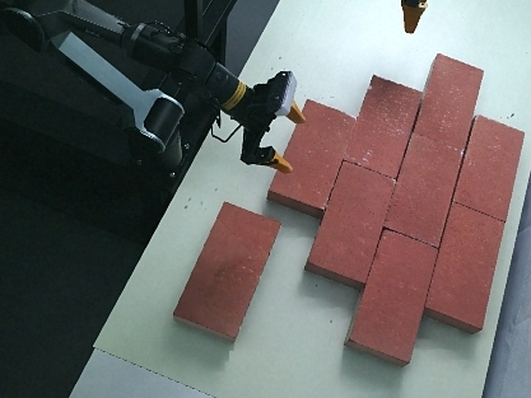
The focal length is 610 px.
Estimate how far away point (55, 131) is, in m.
1.236
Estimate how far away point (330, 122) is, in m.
1.305
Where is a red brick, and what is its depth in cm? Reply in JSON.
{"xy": [396, 318], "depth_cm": 113.9}
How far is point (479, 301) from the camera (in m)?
1.180
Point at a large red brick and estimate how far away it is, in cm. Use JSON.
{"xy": [308, 143], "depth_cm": 127.4}
